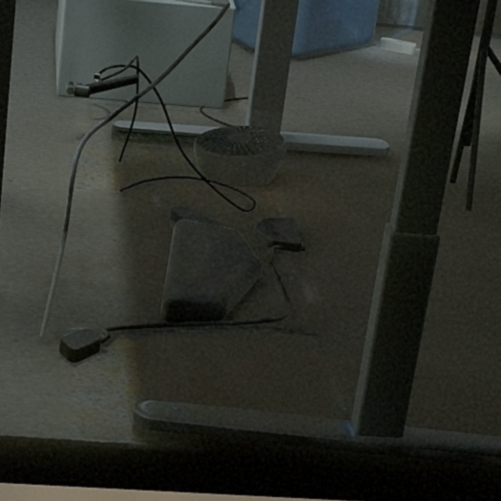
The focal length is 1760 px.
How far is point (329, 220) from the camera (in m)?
3.803
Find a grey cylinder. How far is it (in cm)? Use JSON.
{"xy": [224, 146], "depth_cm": 391.7}
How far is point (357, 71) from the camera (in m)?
4.869
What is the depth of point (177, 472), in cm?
274.1
